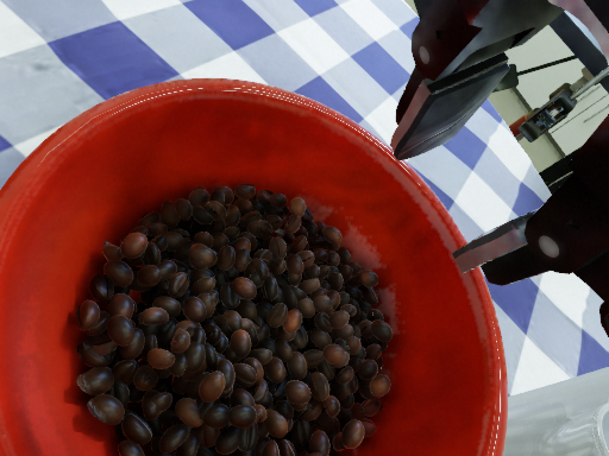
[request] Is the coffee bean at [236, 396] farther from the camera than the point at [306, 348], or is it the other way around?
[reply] point at [306, 348]
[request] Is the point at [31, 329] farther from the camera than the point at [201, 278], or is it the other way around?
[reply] point at [201, 278]
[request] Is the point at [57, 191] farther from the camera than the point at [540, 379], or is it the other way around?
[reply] point at [540, 379]
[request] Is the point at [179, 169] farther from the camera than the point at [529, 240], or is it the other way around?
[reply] point at [179, 169]
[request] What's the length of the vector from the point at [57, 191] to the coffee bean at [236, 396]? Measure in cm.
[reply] 8.1
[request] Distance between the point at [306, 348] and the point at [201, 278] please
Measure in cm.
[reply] 5.2
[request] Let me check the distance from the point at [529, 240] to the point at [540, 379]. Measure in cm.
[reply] 19.0
